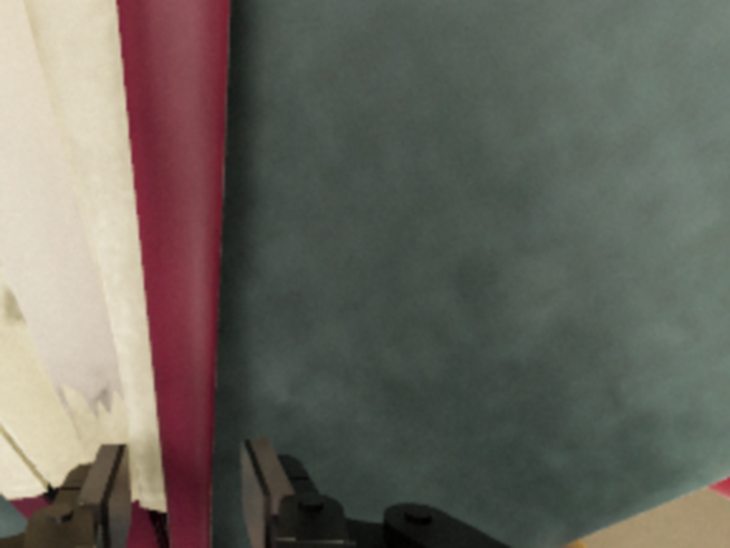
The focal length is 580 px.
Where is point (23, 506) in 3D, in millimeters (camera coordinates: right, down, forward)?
(-115, 79, 166)

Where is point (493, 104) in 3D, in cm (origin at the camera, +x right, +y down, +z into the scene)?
(2.7, -4.0, 16.2)

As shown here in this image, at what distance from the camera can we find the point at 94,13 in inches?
4.99

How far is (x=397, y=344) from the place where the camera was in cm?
17.8

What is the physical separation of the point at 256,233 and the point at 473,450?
0.10m

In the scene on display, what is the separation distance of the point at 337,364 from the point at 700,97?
10.7cm

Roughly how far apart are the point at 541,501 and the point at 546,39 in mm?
135

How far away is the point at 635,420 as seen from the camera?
19.8 centimetres

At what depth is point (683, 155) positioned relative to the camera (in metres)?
0.17

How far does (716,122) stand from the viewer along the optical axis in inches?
6.81

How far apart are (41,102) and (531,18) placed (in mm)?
114

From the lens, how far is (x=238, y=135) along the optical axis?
0.15m

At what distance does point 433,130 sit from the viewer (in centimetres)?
16.1

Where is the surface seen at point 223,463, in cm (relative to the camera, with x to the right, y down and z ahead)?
(-4.8, 6.3, 18.2)

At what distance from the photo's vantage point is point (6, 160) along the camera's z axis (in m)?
0.12

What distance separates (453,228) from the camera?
0.558 feet
